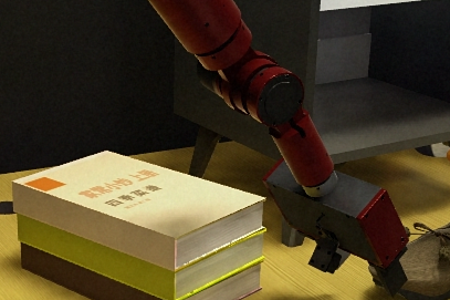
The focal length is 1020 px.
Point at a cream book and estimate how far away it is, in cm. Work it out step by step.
Location: (121, 203)
Endpoints: (26, 177), (239, 240)
Size in pixels = √((239 - 26)² + (240 - 177)²) = 222 px
Actual size ≈ 28.2 cm
Distance = focal length · actual size / size in pixels = 1020 · 28.2 / 222 = 129.6 cm
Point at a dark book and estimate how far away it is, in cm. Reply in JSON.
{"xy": [241, 286], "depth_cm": 123.7}
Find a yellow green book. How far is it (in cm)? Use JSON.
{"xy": [80, 255], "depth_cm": 122.1}
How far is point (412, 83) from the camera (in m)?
1.65
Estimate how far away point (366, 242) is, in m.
1.07
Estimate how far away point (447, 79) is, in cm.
158.4
